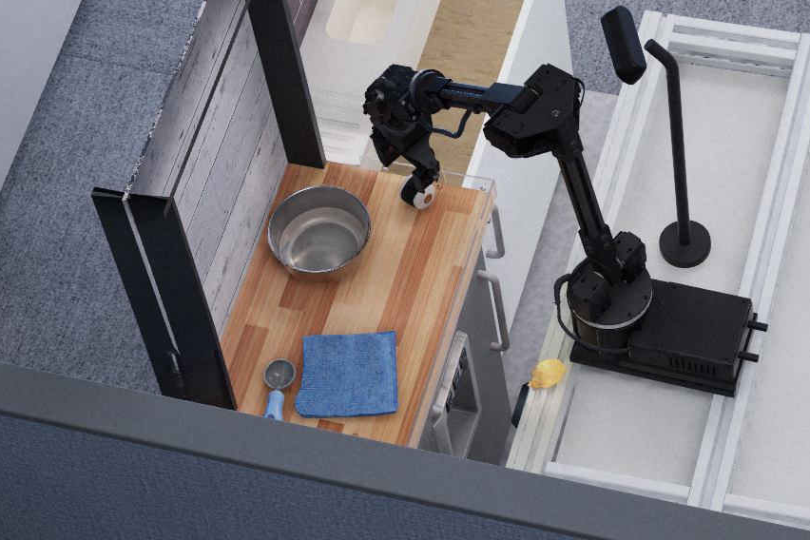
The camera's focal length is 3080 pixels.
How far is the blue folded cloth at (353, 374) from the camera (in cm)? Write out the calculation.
Real size ~ 10.8 cm
Edge pixels: (301, 376), (397, 373)
Size in pixels = sqrt((397 - 301)**2 + (376 - 373)**2) = 96 px
Distance = focal length * real size / size in pixels = 3080 * 10.8 / 96 = 346.5 cm
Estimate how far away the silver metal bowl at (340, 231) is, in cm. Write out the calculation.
Real size ~ 11.8 cm
Edge pixels: (286, 197), (356, 267)
Size in pixels = sqrt((356 - 286)**2 + (267 - 197)**2) = 99 px
Distance = focal length * real size / size in pixels = 3080 * 11.8 / 99 = 367.1 cm
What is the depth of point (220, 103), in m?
3.352
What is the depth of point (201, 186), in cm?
334.4
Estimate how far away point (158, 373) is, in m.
3.428
